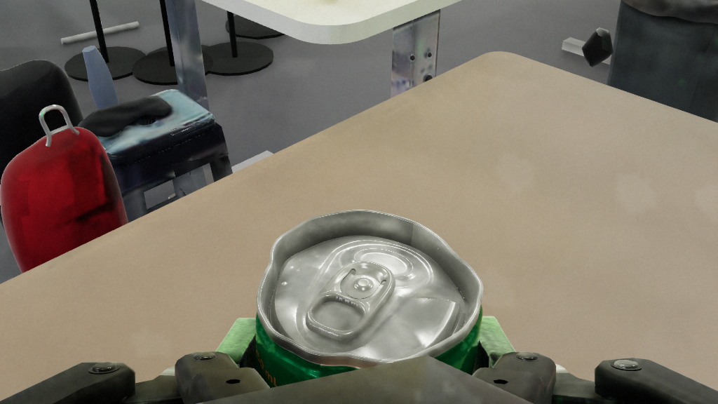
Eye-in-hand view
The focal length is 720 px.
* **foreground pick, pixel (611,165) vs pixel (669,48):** Pixel (611,165).
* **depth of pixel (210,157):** 1.490 m.
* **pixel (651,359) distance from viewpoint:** 0.345 m.
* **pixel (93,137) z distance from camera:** 1.130 m.
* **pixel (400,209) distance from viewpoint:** 0.446 m.
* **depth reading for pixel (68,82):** 1.624 m.
